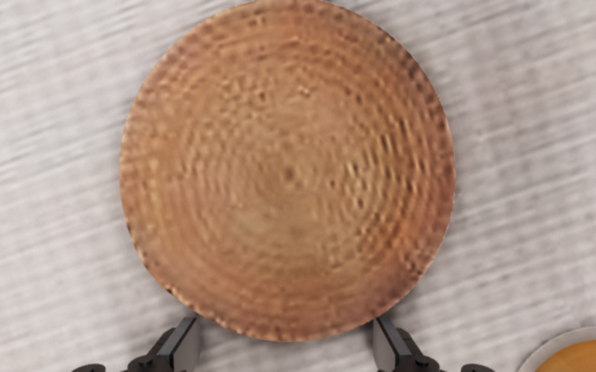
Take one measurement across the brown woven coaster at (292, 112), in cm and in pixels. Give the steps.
Real size ≈ 15.6 cm
Opposite edges: (119, 170), (455, 170)
Size in the image = 455 − 119 = 336 px
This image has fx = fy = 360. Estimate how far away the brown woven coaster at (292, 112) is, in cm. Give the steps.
Depth = focal length × real size ÷ size in the image = 360 × 15.6 ÷ 336 = 16.7 cm
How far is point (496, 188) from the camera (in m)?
0.17
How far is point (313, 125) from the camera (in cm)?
16.4
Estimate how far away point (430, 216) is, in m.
0.17
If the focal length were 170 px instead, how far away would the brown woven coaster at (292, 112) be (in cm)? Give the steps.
Depth = focal length × real size ÷ size in the image = 170 × 15.6 ÷ 336 = 7.9 cm
